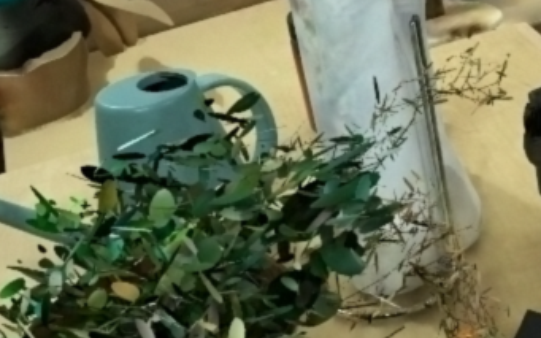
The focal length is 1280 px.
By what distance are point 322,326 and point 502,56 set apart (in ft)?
1.64

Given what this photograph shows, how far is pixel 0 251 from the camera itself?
1273mm

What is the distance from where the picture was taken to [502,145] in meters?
1.23

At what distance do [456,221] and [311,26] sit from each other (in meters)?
0.22

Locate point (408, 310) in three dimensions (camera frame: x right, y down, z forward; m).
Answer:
(0.110, 0.113, 1.014)

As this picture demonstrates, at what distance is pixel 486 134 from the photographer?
1.26m

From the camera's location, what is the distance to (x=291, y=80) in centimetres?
231.8

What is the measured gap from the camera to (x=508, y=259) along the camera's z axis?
3.469 feet

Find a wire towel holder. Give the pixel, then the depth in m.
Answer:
(448, 221), 1.024 m

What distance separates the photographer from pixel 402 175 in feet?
3.26

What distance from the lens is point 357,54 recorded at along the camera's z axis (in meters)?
0.94

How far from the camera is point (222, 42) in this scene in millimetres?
2556

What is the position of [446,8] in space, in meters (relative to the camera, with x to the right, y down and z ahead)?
(0.334, -0.304, 2.415)
